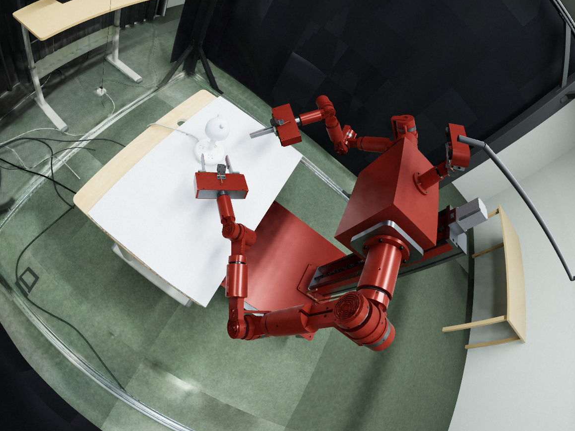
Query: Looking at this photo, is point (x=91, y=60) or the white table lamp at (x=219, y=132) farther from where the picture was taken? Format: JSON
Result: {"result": "point (x=91, y=60)"}
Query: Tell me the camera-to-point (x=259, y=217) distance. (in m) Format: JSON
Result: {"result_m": 0.958}
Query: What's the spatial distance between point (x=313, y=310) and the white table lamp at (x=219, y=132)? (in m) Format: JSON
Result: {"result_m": 0.625}
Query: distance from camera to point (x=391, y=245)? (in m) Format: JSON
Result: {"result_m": 0.551}
